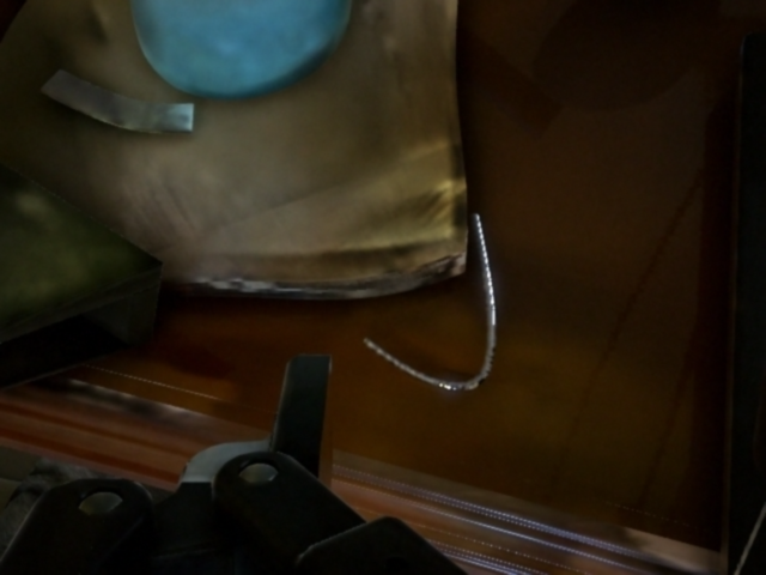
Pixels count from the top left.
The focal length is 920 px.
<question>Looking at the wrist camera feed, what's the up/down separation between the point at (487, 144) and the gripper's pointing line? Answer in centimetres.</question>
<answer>Up 2.2 cm</answer>
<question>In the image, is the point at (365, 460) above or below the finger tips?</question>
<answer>Below</answer>
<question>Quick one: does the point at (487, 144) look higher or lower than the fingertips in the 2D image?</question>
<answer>Higher</answer>
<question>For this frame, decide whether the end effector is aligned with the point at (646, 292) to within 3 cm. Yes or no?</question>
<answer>No</answer>
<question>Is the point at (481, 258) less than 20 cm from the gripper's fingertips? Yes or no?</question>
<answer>Yes</answer>
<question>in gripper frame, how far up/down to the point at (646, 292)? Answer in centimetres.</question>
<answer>Down 1.2 cm</answer>
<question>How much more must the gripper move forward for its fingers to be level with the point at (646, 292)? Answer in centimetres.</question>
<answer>Around 7.7 cm</answer>
